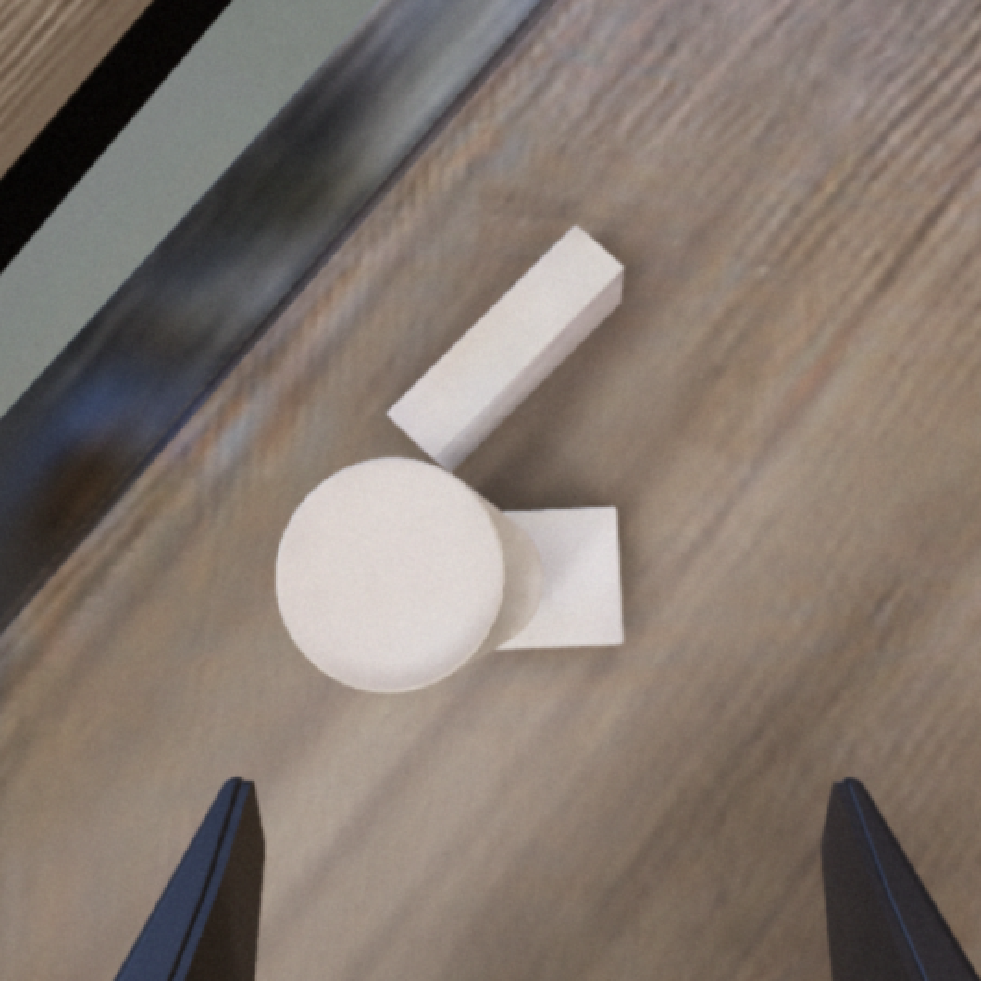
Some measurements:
Ignore everything else; how wide is the wooden cylinder at 378,583? Answer in a sentence.
=> Edge to edge, the wooden cylinder at 378,583 spans 3.0 cm.
Looking at this photo, what's the depth of the wooden cylinder at 378,583? Answer in a sentence.
=> As far as I can tell, the wooden cylinder at 378,583 is 13.0 cm from the camera.
Depth reading at the wooden block at 504,339? Answer in a sentence.
=> The distance from the camera to the wooden block at 504,339 is 22.8 cm.
